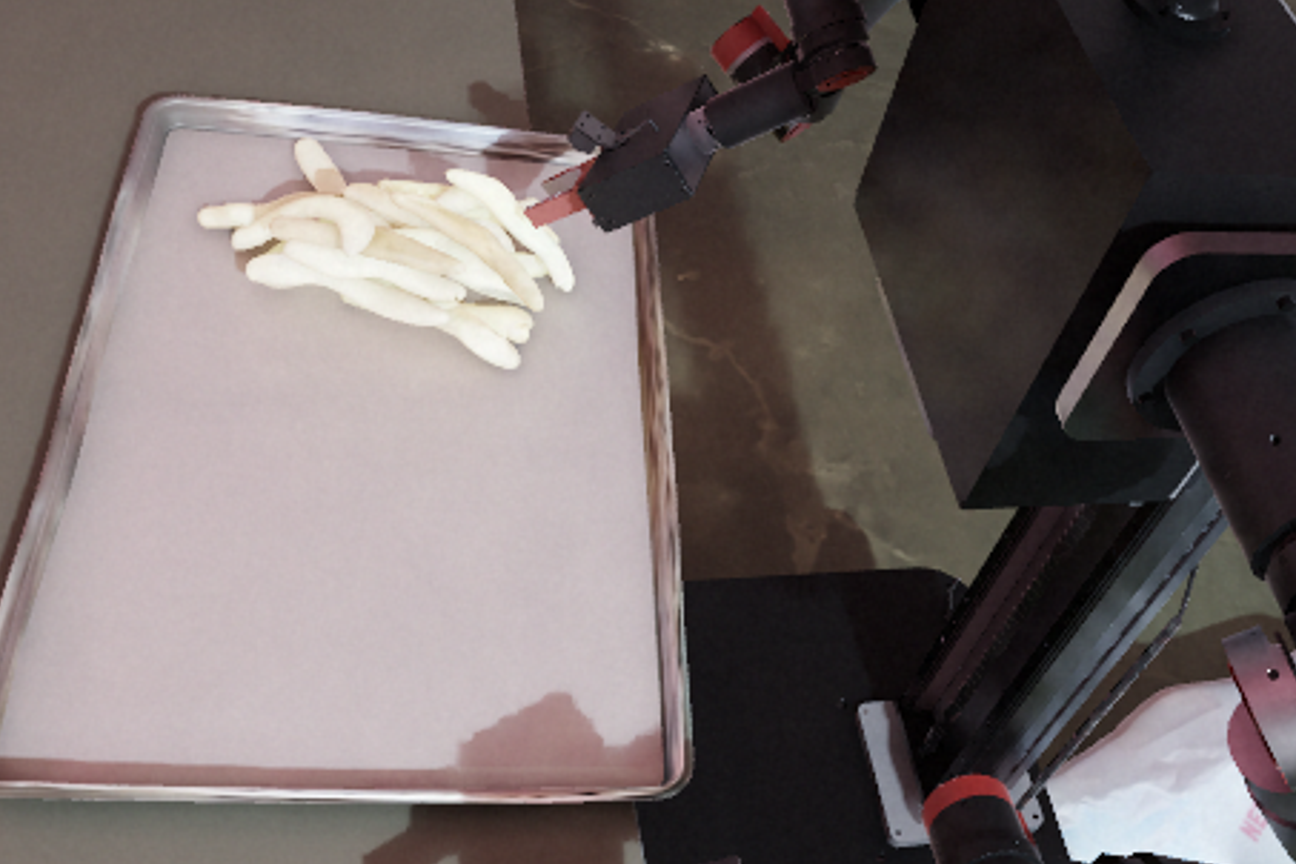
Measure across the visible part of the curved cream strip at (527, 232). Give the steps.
Real span ≈ 13.6 cm
Opposite edges: (461, 168), (571, 276)
Apparent span = √((571 - 461)² + (276 - 168)²) = 154 px
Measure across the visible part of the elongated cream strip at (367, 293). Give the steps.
Real span ≈ 17.3 cm
Opposite edges: (249, 261), (451, 317)
Apparent span = √((451 - 249)² + (317 - 261)²) = 210 px
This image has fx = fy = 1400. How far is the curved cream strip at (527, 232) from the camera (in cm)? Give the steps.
Distance = focal length × real span / apparent span = 1400 × 13.6 / 154 = 123.6 cm
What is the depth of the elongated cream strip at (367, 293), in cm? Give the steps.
Distance = focal length × real span / apparent span = 1400 × 17.3 / 210 = 115.3 cm
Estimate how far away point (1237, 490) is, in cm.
69.6
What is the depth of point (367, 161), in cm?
133.7
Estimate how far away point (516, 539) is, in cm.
109.6
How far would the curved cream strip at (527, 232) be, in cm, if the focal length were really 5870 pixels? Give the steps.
Distance = focal length × real span / apparent span = 5870 × 13.6 / 154 = 518.4 cm
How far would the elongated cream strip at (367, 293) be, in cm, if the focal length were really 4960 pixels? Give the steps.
Distance = focal length × real span / apparent span = 4960 × 17.3 / 210 = 408.6 cm
